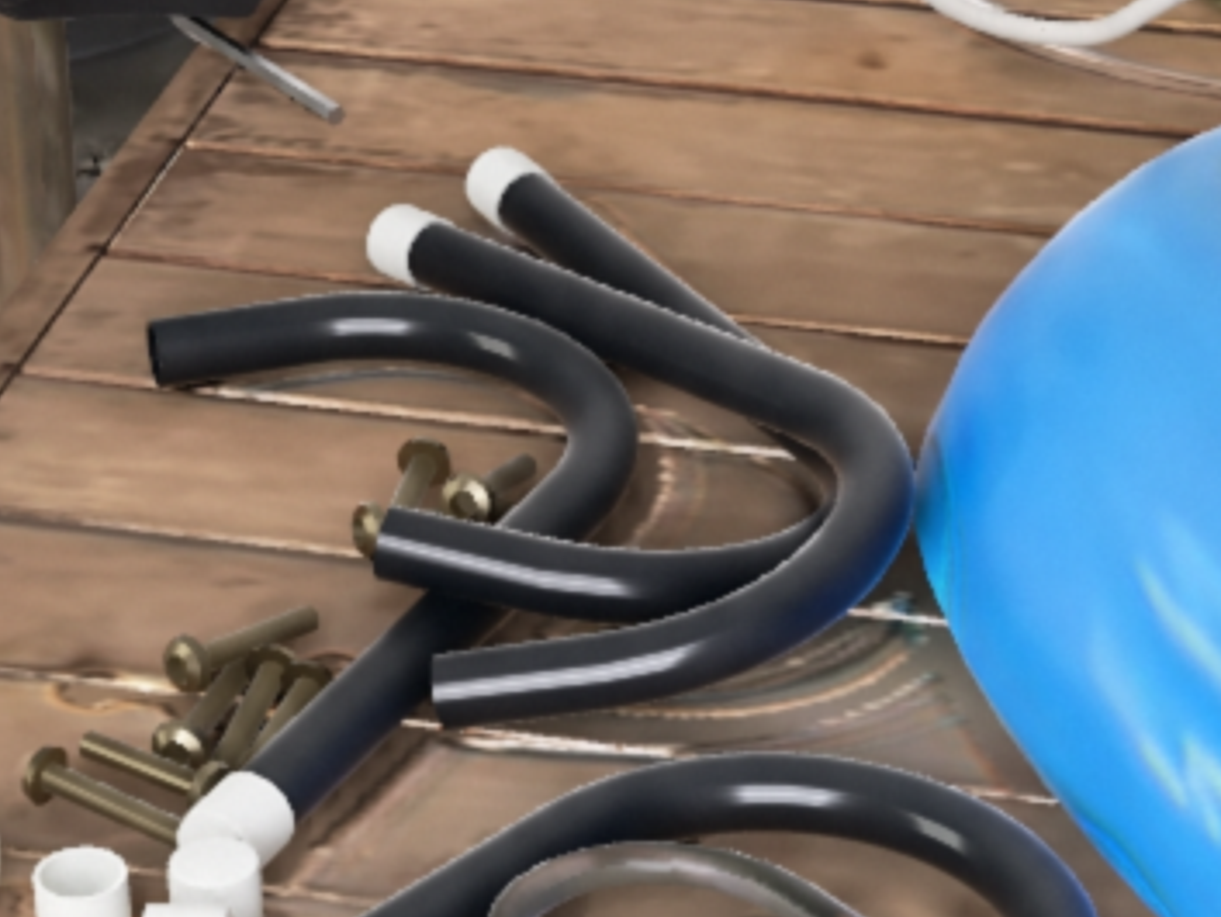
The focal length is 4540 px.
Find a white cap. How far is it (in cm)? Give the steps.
Pixel: (70, 877)
Opposite edges: (35, 911), (127, 902)
Apparent size = √((127 - 35)² + (911 - 902)²) = 92 px
Actual size ≈ 1.4 cm
Depth = focal length · actual size / apparent size = 4540 · 1.4 / 92 = 69.1 cm
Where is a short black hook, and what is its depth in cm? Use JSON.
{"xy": [793, 603], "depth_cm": 74.5}
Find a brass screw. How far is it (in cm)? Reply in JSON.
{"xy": [122, 759], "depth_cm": 73.8}
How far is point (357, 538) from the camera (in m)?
0.79
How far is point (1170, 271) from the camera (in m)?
0.76
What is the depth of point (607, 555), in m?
0.76
